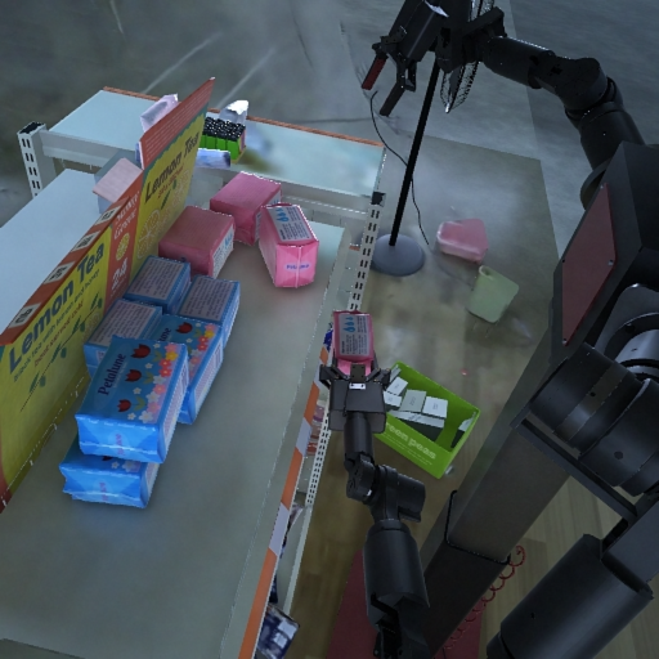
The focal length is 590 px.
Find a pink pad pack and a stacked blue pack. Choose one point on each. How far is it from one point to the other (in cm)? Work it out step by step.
Pink pad pack: pixel (291, 240), depth ~ 104.3 cm
Stacked blue pack: pixel (131, 376), depth ~ 70.3 cm
Difference across the image ~ 27.4 cm
Depth difference = 104.3 - 70.3 = 34.0 cm
Total distance = sqrt(difference across the image**2 + depth difference**2) = sqrt(27.4**2 + 34.0**2) = 43.7 cm
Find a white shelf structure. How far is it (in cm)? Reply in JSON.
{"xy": [367, 249], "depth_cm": 129.8}
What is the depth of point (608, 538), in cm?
55.2
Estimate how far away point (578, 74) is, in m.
1.076
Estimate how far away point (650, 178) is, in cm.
82.8
